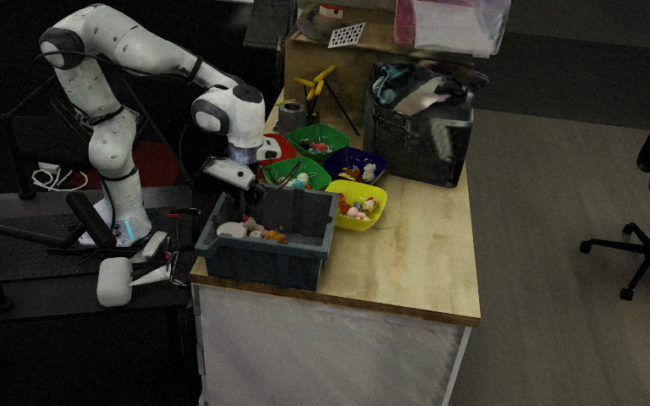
- Is the dark teal cloth at [401, 70] located more distant from the camera compared to point [262, 328]? Reply YES or NO.
= YES.
- What's the camera's distance to point [545, 347]? I need it in m.
= 2.64
- Is the separation between point [405, 102] and the camera under 5 m? Reply YES or NO.
= YES.
- Distance of point [421, 405] from the lens? I need it in m.
= 1.84
- Report the depth value at point [446, 303]. I need it in m.
= 1.59
- the depth at point [425, 372]? I need it in m.
= 1.74
- distance camera point [431, 294]
I need it in m.
= 1.62
